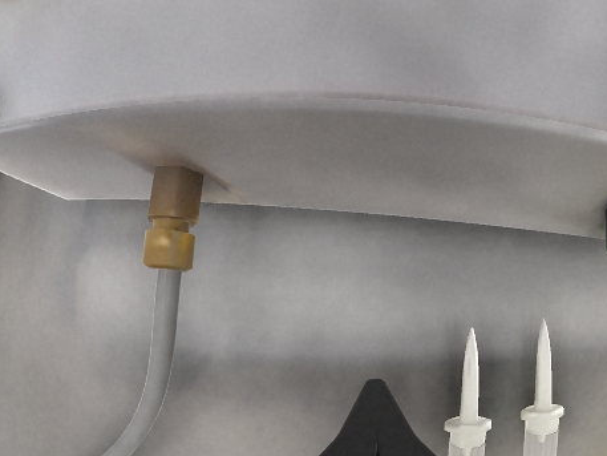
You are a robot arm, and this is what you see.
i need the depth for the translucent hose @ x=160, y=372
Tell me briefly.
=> The depth is 0.093 m.
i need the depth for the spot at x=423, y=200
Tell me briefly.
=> The depth is 0.100 m.
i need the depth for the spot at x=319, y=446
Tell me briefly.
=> The depth is 0.117 m.
